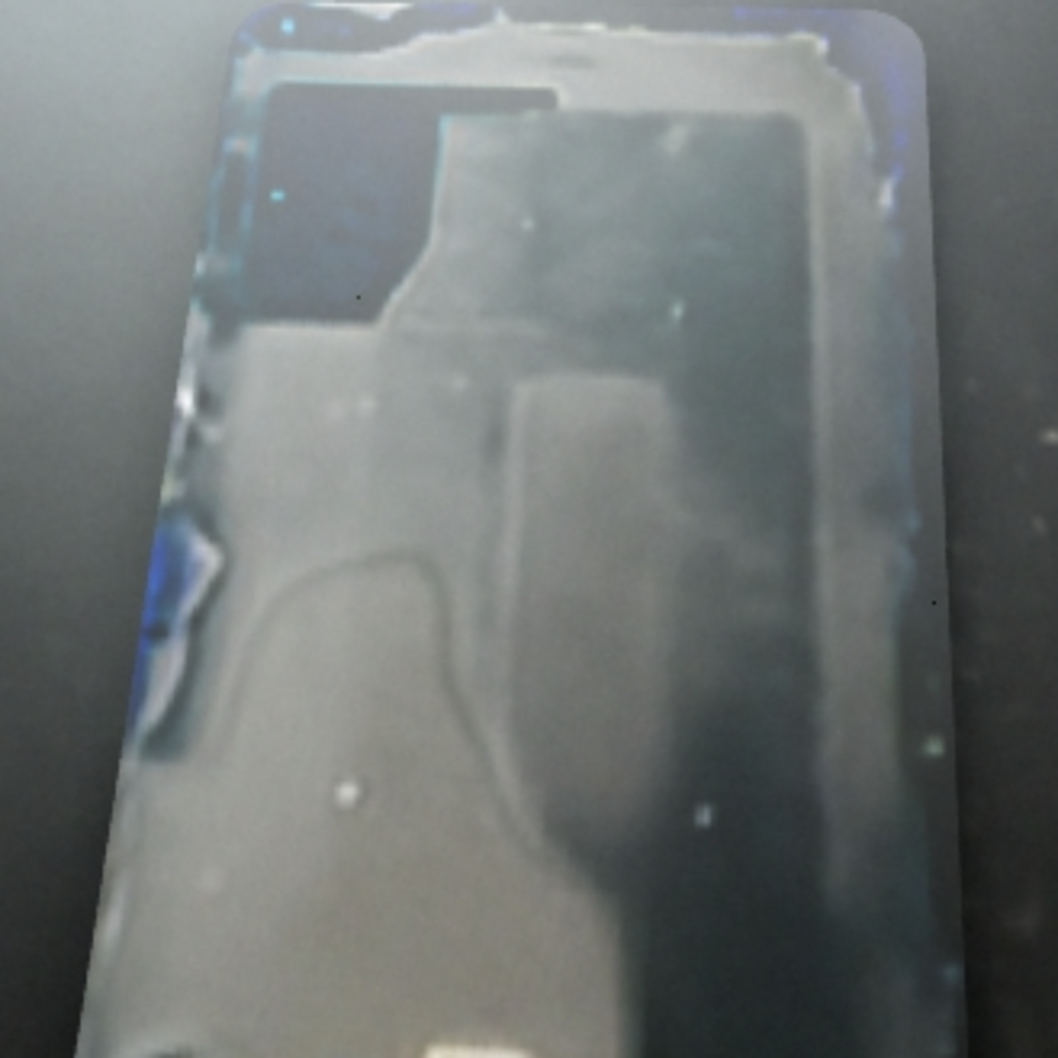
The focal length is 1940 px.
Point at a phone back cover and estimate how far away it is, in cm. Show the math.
Pixel: (438, 596)
Endpoints: (132, 680), (951, 680)
Span in the image = 951 - 132 = 819 px
True span: about 7.1 cm
Distance from the camera = focal length * true span / span in the image = 1940 * 7.1 / 819 = 16.8 cm
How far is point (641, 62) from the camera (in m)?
0.199
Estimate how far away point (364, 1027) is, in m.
0.155
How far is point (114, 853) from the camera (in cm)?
16.2
